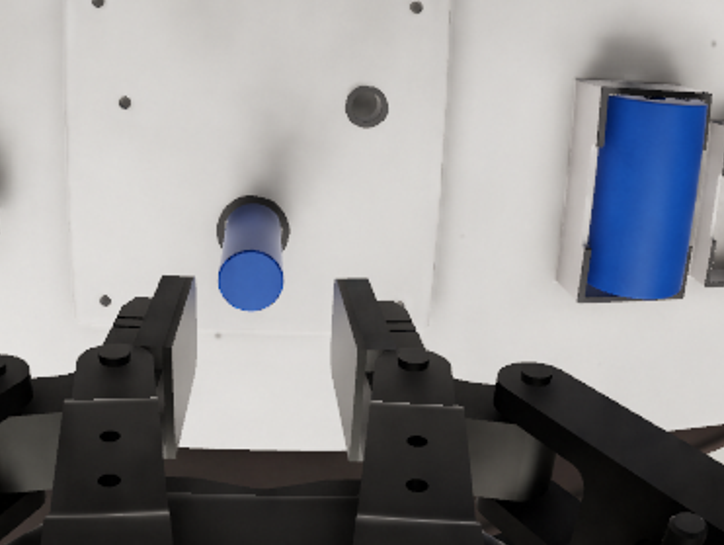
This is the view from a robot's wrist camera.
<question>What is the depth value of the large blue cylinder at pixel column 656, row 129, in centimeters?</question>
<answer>20.3</answer>
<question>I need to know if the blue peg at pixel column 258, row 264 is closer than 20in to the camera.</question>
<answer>yes</answer>
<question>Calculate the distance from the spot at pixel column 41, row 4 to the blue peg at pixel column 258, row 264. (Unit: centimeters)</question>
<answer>10.3</answer>
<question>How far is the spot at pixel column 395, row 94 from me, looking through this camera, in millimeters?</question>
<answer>214</answer>
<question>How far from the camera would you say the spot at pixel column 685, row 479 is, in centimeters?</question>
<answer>9.0</answer>
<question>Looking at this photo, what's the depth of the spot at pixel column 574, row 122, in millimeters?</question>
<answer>230</answer>
